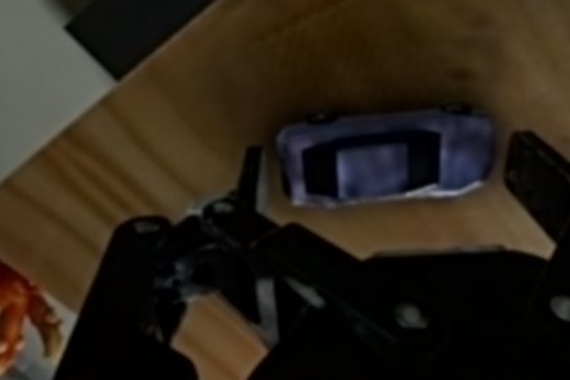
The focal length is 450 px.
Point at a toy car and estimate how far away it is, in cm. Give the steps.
Pixel: (419, 162)
Opposite edges: (279, 162), (495, 146)
Apparent size = sqrt((495 - 279)^2 + (162 - 146)^2) = 217 px
Actual size ≈ 7.5 cm
Depth = focal length * actual size / apparent size = 450 * 7.5 / 217 = 15.6 cm
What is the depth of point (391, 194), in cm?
15.1
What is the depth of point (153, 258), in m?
0.099
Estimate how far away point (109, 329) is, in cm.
8.0
